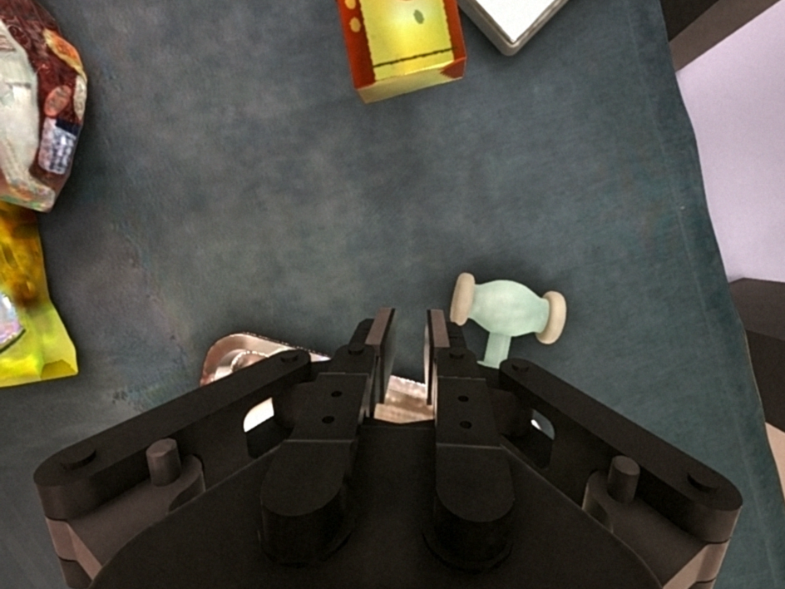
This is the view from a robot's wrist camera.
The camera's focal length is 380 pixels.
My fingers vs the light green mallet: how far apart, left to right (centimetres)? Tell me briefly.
Looks like 6.1cm to the right.
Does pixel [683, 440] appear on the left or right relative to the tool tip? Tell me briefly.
My answer: right.
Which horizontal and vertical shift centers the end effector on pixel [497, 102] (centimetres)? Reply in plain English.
Needs 5.5cm to the right and 10.8cm up to point at pixel [497, 102].
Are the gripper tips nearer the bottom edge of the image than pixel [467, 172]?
Yes.
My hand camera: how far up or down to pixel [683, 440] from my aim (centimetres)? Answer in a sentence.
Pixel [683, 440] is 12.4cm down.
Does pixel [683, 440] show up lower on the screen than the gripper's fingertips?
Yes.
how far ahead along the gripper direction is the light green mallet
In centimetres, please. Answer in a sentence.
I'd say 7.6cm.
